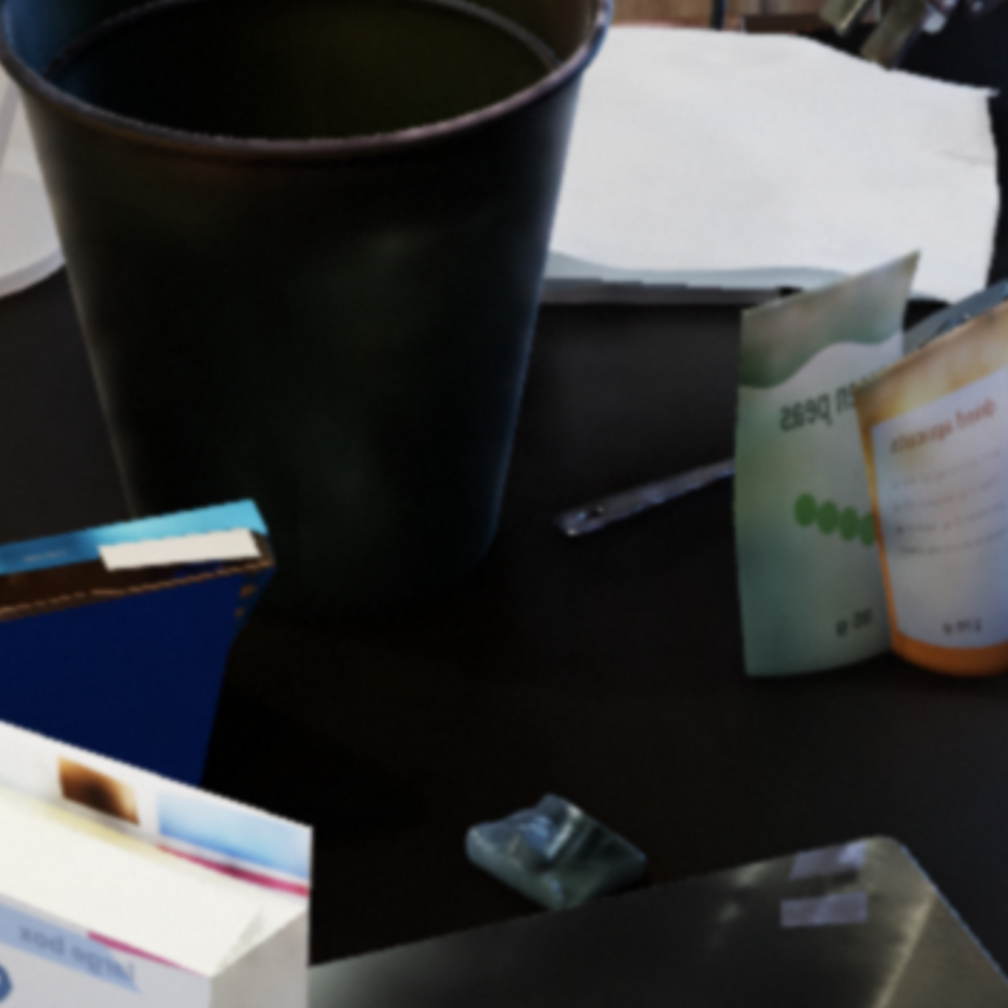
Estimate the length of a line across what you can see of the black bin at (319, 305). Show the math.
Actual span ≈ 22.9 cm
Opposite edges: (43, 178), (541, 290)
Span in pixels = √((541 − 43)² + (290 − 178)²) = 510 px
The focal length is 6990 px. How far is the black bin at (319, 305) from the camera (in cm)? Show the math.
Depth = focal length × actual span ÷ span in pixels = 6990 × 22.9 ÷ 510 = 313.9 cm
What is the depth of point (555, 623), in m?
3.179
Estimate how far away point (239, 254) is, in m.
3.047
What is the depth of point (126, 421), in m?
3.156
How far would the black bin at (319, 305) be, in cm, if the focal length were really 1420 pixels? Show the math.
Depth = focal length × actual span ÷ span in pixels = 1420 × 22.9 ÷ 510 = 63.8 cm
